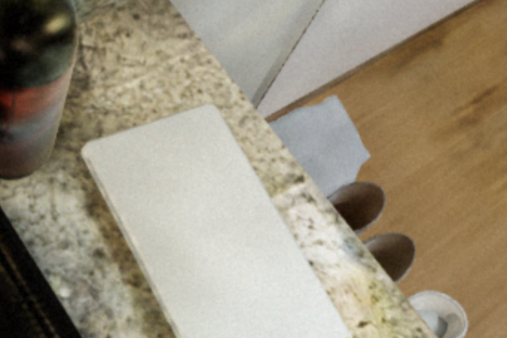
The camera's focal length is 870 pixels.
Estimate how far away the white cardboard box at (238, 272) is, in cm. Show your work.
Real size ≈ 12.5 cm
Opposite edges: (165, 316), (294, 239)
Size in the image = sqrt((294 - 165)^2 + (316 - 239)^2) = 150 px
Depth = focal length * real size / size in the image = 870 * 12.5 / 150 = 72.5 cm
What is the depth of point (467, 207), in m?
1.852
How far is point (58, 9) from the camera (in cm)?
62.0
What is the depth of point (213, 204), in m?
0.720
